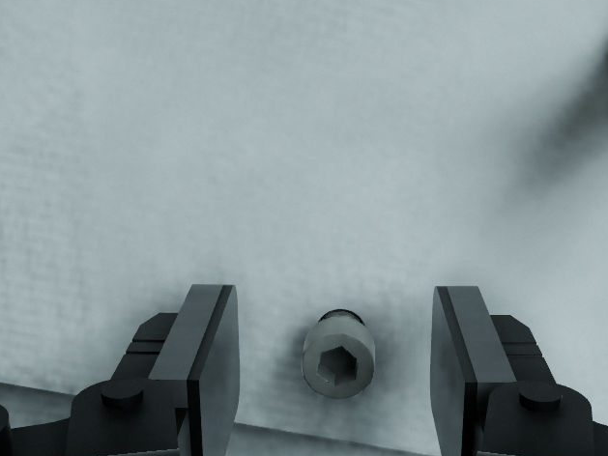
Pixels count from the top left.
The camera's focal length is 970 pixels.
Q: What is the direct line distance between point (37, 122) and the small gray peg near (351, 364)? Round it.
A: ~3 in
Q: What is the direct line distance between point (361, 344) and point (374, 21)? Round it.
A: ~2 in
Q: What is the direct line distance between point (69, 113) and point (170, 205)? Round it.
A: ~1 in
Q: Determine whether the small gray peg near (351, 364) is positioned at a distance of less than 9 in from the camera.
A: yes
